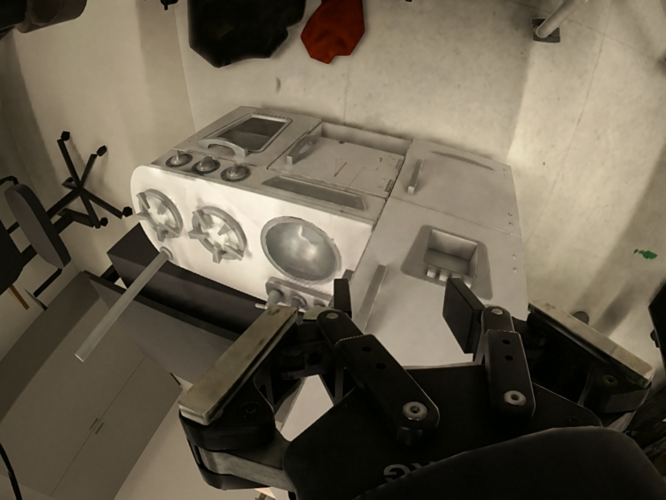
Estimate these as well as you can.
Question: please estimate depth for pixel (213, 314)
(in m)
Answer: About 0.923 meters.

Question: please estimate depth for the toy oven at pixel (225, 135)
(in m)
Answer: About 0.780 meters.

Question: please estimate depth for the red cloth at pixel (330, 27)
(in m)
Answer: About 0.723 meters.

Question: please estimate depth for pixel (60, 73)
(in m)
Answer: About 1.166 meters.

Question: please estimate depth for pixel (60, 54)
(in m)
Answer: About 1.085 meters.

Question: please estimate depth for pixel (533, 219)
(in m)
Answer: About 0.892 meters.

